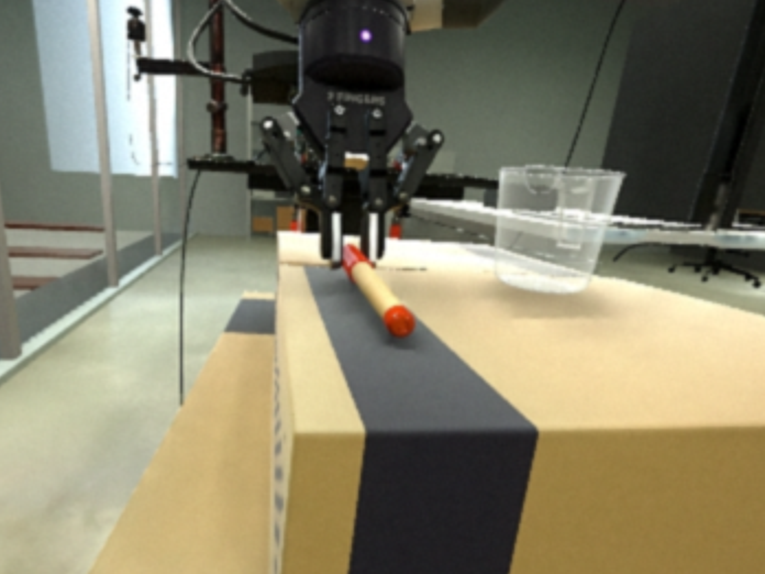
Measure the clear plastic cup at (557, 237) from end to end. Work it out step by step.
Physical size ≈ 8.4 cm
Edge pixels: (554, 292), (563, 167)
Size in pixels = sqrt((563 - 554)^2 + (292 - 167)^2) = 125 px
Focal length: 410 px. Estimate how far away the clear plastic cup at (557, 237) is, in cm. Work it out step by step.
Distance = focal length * physical size / size in pixels = 410 * 8.4 / 125 = 27.6 cm
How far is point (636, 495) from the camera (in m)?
0.13
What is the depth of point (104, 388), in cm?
149.5
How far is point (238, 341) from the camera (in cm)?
46.1
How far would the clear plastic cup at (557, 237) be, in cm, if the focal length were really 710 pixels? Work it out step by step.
Distance = focal length * physical size / size in pixels = 710 * 8.4 / 125 = 47.7 cm
